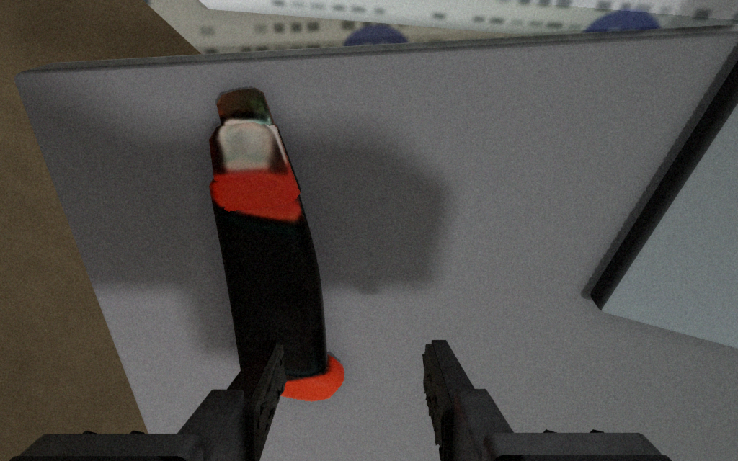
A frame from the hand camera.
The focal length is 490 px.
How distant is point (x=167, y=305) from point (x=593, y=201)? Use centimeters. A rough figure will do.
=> 18 centimeters
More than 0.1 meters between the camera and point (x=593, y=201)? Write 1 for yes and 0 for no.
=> 1
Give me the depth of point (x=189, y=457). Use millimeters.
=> 77 millimeters
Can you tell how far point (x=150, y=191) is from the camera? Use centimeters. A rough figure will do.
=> 18 centimeters
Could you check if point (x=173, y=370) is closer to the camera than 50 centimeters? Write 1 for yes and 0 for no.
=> 1
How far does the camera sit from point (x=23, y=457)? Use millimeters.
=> 75 millimeters
